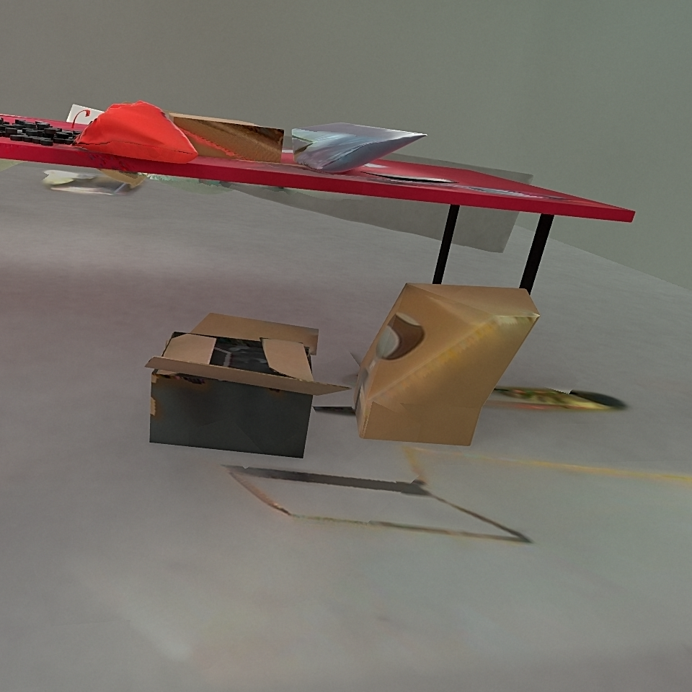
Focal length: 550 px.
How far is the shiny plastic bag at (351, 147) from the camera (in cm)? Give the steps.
Physical span: about 42.1 cm
Edge pixels: (292, 147), (402, 147)
Span in pixels = 402 - 292 = 110 px
Distance from the camera = focal length * physical span / span in pixels = 550 * 42.1 / 110 = 210.5 cm
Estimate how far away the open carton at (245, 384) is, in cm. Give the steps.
Physical span: about 49.0 cm
Edge pixels: (151, 374), (330, 393)
Span in pixels = sqrt((330 - 151)^2 + (393 - 374)^2) = 180 px
Distance from the camera = focal length * physical span / span in pixels = 550 * 49.0 / 180 = 149.7 cm
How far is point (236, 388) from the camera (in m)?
1.531
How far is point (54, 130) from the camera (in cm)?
176.2
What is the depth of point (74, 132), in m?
1.941
